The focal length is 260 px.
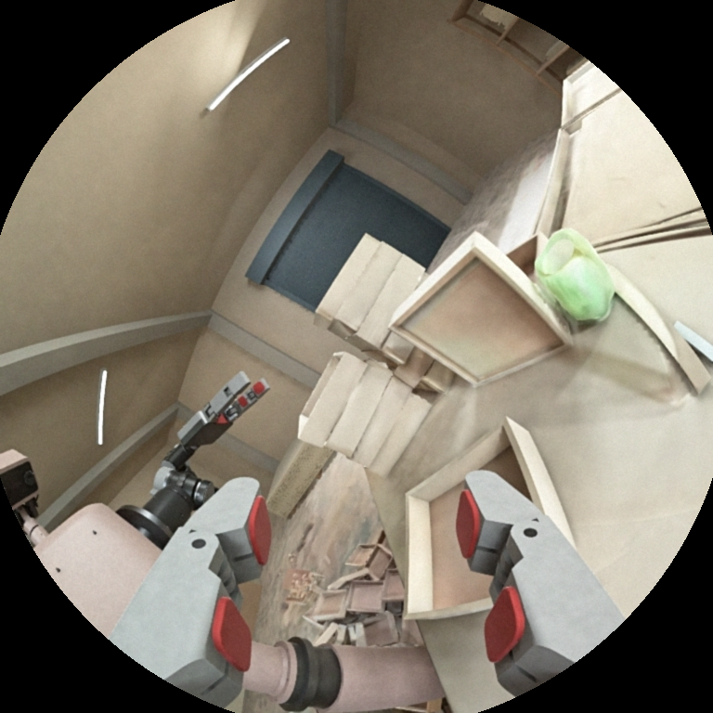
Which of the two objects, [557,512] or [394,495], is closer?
[557,512]

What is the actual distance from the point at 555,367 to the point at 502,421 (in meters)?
0.120

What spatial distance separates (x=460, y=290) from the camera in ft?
0.999

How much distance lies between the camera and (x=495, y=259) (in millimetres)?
247

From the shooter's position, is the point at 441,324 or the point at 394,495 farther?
the point at 394,495

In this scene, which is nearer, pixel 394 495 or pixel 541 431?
pixel 541 431

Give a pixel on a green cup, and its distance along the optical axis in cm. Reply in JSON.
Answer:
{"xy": [563, 258], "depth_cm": 25.9}

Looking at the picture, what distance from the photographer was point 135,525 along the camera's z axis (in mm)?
286

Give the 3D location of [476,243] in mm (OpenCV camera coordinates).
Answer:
(130, -122, 242)

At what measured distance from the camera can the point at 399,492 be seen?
474 mm

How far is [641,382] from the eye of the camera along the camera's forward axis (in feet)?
0.492

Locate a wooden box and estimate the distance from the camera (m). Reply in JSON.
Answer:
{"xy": [488, 342], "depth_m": 0.356}

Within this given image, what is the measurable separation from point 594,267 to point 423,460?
43.3 centimetres

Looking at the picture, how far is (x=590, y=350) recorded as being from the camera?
23.6 cm

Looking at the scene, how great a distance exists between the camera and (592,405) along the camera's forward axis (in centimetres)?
20.5

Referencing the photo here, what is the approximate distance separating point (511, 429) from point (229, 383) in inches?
22.49

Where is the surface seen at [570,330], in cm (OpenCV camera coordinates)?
(30.7, -3.7, 28.3)

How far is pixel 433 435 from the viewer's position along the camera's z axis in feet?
1.601

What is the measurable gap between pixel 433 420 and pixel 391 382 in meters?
0.121
